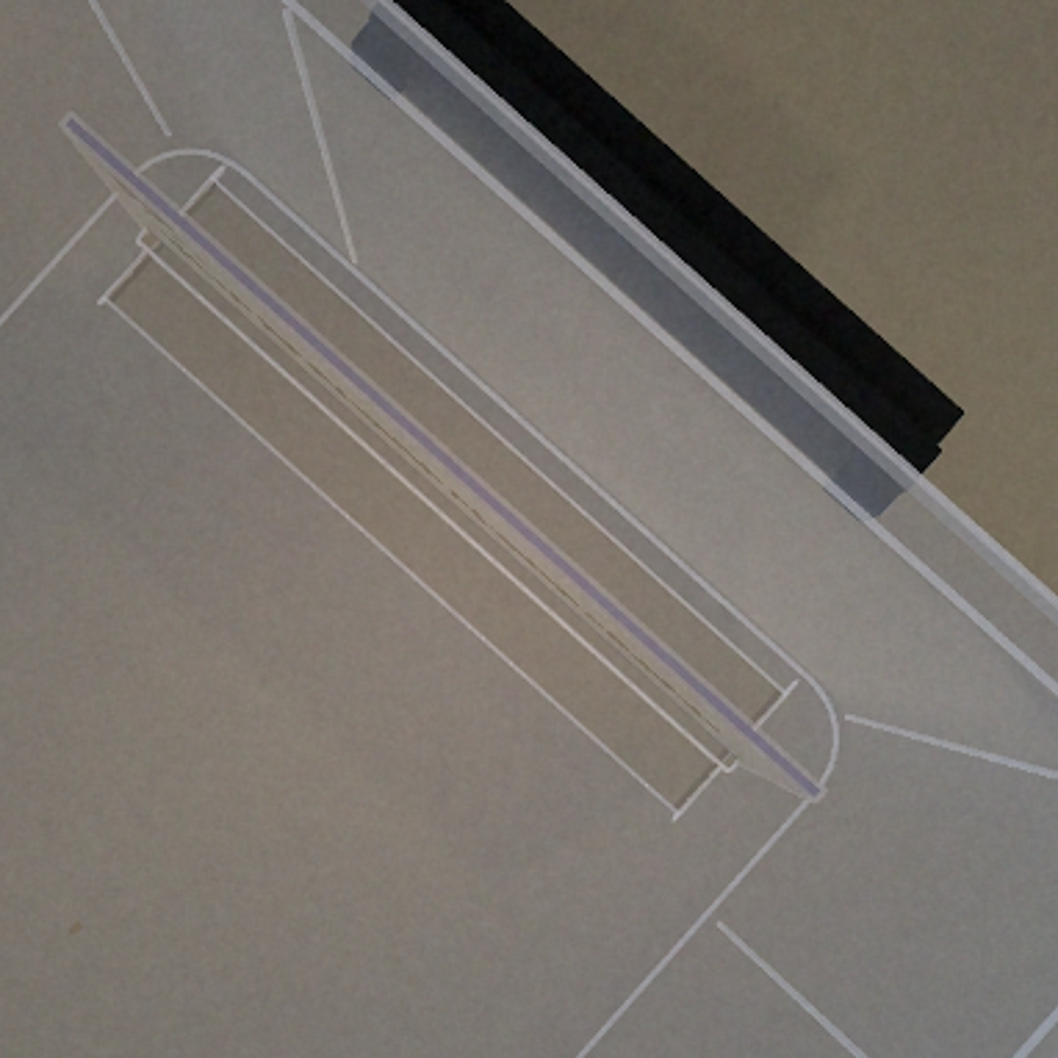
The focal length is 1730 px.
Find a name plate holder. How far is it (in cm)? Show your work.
Position in the image: (242, 319)
Edge pixels: (100, 179), (769, 780)
Span in the image = √((769 − 100)² + (780 − 179)²) = 899 px
Real span ≈ 21.2 cm
Distance from the camera = focal length × real span ÷ span in the image = 1730 × 21.2 ÷ 899 = 40.8 cm
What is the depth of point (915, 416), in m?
0.322
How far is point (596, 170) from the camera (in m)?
0.312
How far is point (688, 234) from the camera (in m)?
0.312
